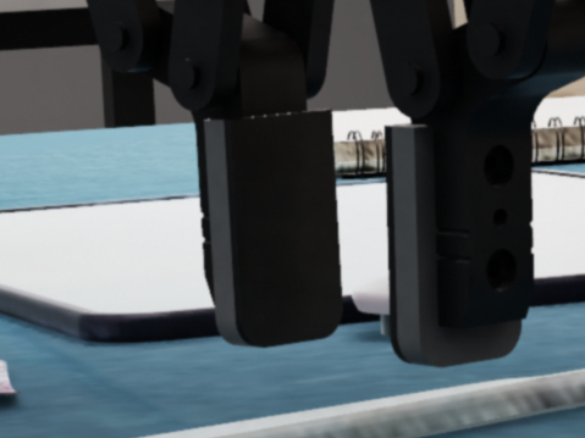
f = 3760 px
camera-to-spot at pixel (403, 116) distance - 1311 mm
depth at the spot at pixel (227, 276) - 609 mm
point-to-point distance the white board at (117, 289)–the spot at pixel (524, 137) - 258 mm
distance camera to the white board at (117, 289) - 823 mm
estimated depth of the spot at pixel (479, 1) - 557 mm
